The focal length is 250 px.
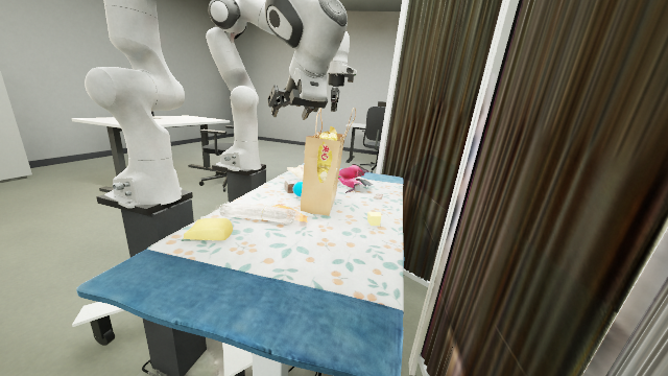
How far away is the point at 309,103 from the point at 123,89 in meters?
0.473

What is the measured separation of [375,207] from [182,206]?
26.96 inches

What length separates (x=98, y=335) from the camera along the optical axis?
1.058 meters

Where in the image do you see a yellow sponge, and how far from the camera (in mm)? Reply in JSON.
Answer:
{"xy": [225, 229], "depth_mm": 656}

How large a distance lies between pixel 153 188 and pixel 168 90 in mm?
300

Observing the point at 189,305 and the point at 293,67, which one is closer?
the point at 189,305

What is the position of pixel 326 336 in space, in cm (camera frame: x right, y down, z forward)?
(-1.3, 24.4, 40.9)

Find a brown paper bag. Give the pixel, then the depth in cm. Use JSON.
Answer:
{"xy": [319, 204], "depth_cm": 84.1}

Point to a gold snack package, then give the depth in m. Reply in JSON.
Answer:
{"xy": [324, 149], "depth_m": 0.794}

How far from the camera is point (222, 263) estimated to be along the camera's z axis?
560 millimetres

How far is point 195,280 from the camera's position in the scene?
0.505m

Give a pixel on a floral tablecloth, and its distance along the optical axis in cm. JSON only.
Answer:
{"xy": [306, 247], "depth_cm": 65.5}

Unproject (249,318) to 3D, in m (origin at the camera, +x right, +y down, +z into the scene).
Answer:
(-0.145, 0.224, 0.430)

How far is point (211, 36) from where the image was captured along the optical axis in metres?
1.042

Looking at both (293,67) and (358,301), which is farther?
(293,67)

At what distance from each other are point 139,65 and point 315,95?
54.4 cm

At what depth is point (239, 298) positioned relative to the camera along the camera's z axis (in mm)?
470

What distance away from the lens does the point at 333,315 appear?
1.478 ft

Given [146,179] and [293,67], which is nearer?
[293,67]

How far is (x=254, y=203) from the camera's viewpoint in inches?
35.24

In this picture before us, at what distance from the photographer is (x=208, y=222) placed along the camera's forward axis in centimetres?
66.0
